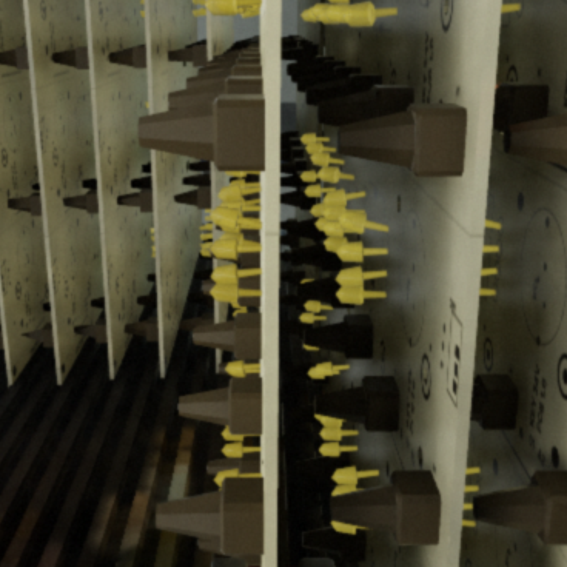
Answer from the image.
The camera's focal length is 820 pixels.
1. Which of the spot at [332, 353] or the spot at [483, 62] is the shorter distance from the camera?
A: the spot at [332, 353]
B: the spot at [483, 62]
B
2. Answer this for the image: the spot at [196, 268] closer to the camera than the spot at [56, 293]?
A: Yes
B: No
B
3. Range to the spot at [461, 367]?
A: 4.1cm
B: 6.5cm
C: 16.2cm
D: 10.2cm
D
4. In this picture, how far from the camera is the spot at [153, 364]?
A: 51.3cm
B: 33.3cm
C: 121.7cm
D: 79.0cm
B
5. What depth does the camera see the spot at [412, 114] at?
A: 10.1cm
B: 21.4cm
A
